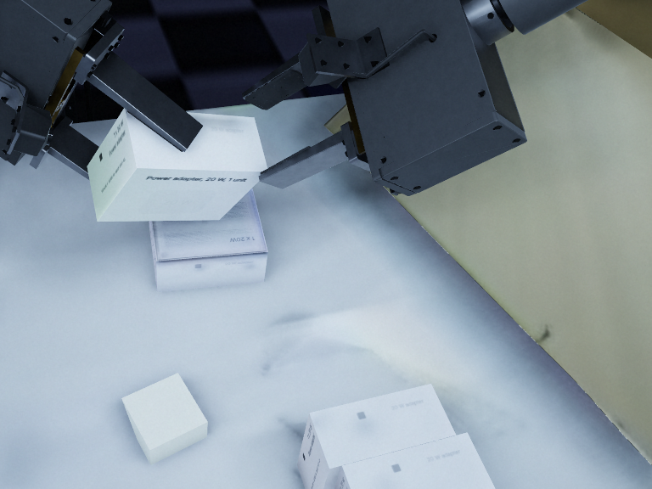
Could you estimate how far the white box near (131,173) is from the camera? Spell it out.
four hundred eighty-nine millimetres
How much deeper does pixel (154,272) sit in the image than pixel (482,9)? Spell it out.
two hundred seventy-five millimetres
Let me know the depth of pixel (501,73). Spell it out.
four hundred fifty-five millimetres
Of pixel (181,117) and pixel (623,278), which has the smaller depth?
pixel (181,117)
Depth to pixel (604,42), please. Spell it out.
seven hundred twenty-five millimetres
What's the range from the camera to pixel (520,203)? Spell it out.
six hundred ninety-five millimetres
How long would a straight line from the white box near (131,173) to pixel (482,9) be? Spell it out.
two hundred thirty-six millimetres
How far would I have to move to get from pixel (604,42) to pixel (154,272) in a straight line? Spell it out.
four hundred seventy-four millimetres
